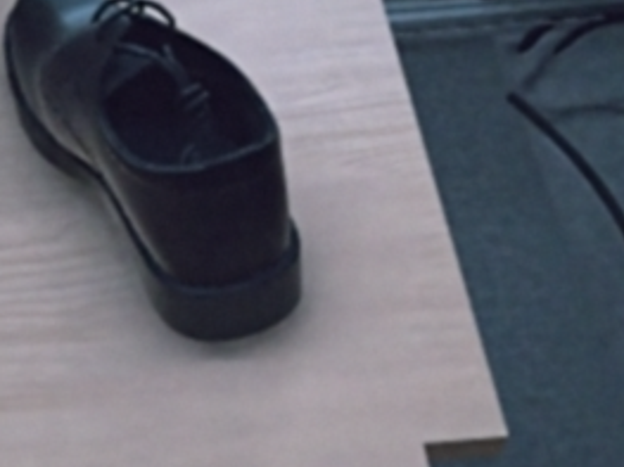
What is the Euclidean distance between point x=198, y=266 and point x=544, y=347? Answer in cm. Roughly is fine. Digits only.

101

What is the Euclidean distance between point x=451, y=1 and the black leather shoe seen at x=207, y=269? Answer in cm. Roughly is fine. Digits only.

143

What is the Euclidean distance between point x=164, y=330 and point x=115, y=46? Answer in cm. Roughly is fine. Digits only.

14

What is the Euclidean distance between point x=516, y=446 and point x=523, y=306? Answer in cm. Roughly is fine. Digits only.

22

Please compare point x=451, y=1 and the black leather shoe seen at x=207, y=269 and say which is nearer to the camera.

black leather shoe seen at x=207, y=269

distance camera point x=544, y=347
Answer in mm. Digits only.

1481

